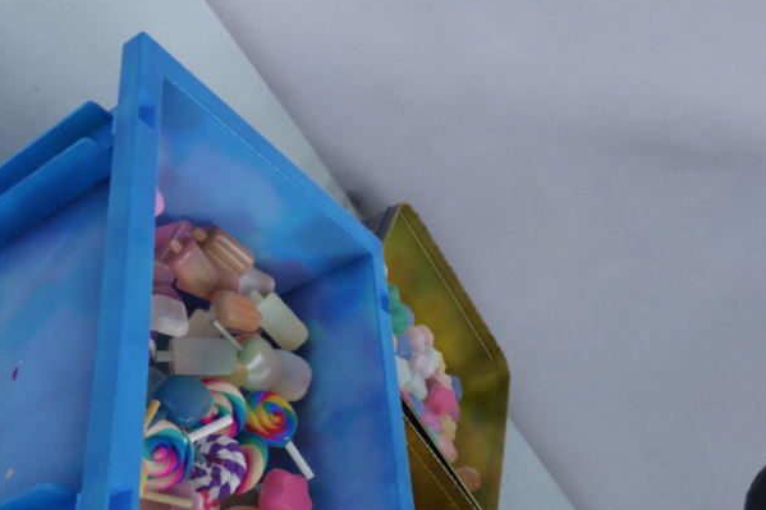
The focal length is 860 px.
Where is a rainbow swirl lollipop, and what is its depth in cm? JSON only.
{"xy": [255, 445], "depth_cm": 32.9}
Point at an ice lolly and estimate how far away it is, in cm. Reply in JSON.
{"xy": [241, 261], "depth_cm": 36.3}
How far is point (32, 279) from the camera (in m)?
0.289
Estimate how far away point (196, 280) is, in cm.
34.8
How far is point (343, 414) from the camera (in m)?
0.356
